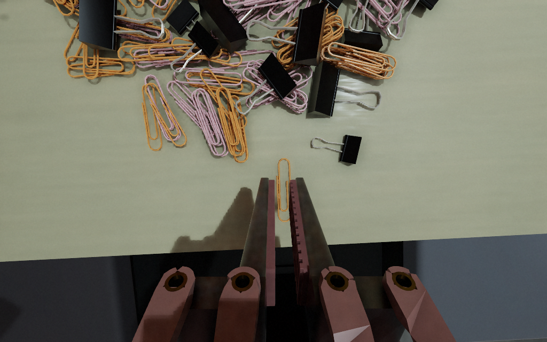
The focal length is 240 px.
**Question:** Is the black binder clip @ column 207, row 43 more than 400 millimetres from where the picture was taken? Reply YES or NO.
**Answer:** NO.

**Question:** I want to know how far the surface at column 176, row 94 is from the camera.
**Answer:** Around 169 millimetres.

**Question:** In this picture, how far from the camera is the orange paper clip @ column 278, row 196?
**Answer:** Approximately 174 millimetres.

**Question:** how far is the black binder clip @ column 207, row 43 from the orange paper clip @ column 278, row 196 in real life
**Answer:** About 113 millimetres.

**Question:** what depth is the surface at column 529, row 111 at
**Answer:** The depth is 171 millimetres.

